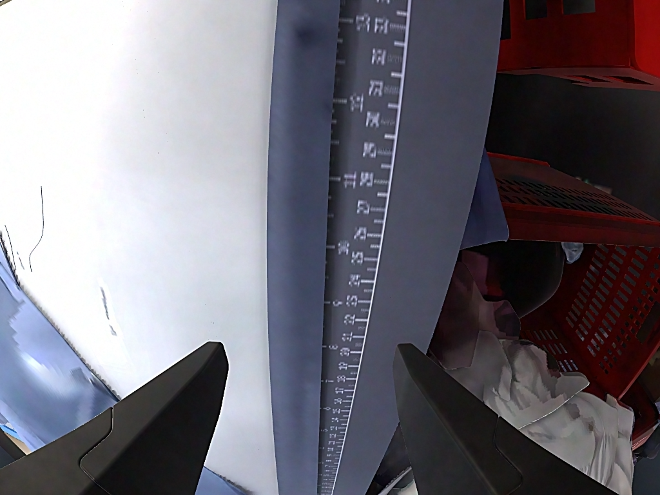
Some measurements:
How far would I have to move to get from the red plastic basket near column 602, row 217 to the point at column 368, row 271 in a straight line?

19.3 inches

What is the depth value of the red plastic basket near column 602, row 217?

15.6 inches

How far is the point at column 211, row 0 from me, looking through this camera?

3.1 inches

